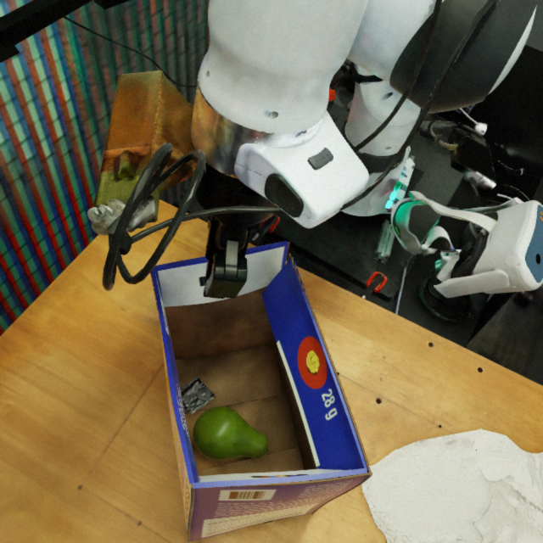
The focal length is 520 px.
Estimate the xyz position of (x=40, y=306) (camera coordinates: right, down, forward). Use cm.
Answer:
(-34.5, 5.3, 77.4)

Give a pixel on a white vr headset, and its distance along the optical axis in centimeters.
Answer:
(513, 226), 80.6 centimeters

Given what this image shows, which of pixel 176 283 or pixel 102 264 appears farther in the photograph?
pixel 102 264

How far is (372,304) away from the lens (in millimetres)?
839

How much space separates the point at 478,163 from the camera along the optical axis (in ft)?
3.76

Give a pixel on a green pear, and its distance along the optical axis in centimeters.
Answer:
(226, 433), 63.0 centimeters

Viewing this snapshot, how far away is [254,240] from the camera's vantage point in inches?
36.71

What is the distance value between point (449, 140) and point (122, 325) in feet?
2.85

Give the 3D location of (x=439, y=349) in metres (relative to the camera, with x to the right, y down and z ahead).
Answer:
(0.262, 0.122, 0.804)

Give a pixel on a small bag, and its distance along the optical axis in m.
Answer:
(190, 387), 0.719 m

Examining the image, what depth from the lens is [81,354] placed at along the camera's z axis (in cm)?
73.8

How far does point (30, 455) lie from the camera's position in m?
0.66

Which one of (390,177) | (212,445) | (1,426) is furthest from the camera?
(390,177)

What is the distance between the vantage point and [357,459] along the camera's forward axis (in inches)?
18.92

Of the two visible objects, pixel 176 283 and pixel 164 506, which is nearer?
pixel 176 283

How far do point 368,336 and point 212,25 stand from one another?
59.5cm

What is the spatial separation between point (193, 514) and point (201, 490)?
0.09 m

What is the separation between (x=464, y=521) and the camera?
66.0 centimetres

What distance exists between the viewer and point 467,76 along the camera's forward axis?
1.037ft

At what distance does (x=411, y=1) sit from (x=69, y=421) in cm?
62.6
